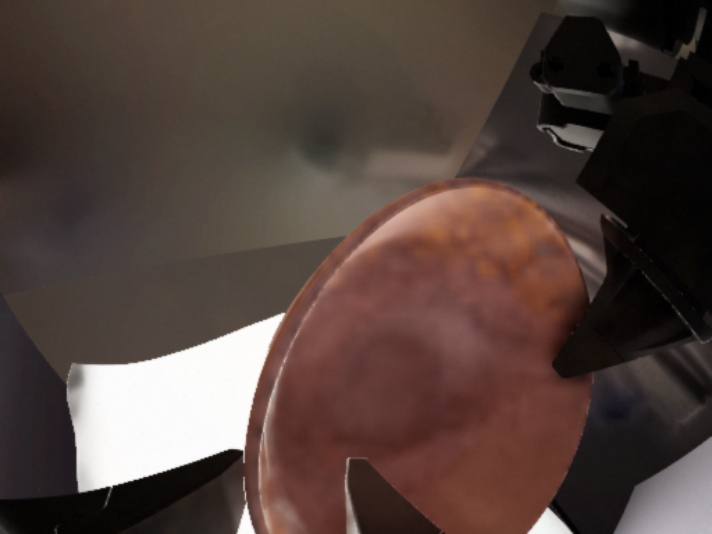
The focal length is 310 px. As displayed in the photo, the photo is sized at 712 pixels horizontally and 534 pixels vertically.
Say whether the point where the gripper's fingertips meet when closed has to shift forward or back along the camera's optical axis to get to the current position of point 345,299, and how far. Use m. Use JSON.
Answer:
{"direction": "forward", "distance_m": 0.061}

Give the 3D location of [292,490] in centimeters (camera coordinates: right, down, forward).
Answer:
(-2.2, 7.6, 8.5)

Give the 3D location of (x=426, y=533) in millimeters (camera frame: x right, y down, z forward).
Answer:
(9, 34, 28)

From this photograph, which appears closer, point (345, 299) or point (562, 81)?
point (562, 81)

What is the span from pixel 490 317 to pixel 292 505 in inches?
4.82

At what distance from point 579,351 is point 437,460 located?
0.088m

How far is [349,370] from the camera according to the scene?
13.1cm

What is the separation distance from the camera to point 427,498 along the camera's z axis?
0.383 ft

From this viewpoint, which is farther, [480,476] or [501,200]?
[480,476]

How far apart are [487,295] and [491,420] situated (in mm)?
68

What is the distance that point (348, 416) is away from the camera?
0.420ft

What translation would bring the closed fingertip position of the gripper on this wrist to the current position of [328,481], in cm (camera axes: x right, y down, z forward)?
(0.2, 4.0, 4.6)

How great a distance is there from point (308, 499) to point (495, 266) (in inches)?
4.83

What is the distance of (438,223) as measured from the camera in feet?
0.337

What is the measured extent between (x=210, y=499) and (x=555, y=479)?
14.4 centimetres

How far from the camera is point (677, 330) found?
64 mm

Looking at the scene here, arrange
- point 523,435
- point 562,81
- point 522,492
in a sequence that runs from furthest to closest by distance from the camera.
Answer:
point 523,435 > point 522,492 > point 562,81

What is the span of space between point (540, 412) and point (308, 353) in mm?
118

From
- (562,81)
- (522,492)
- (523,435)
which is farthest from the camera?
(523,435)

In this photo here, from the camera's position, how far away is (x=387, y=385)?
5.50 inches

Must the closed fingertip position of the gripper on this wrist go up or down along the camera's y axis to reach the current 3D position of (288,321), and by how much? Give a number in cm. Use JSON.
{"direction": "up", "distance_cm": 3.9}

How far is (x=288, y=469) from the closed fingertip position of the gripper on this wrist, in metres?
0.039

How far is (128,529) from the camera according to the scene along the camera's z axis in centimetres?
2.1

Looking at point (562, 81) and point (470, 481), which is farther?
point (470, 481)

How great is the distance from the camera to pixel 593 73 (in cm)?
6.4

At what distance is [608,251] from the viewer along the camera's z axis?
0.084m

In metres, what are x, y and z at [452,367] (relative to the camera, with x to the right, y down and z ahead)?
(0.051, 0.053, 0.152)
